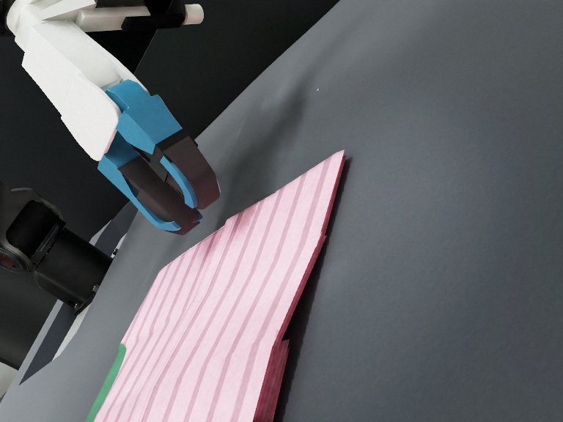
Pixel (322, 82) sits 23 inches from the camera.
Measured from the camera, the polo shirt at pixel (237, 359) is 14 inches away.
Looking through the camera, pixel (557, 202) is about 10 inches away.
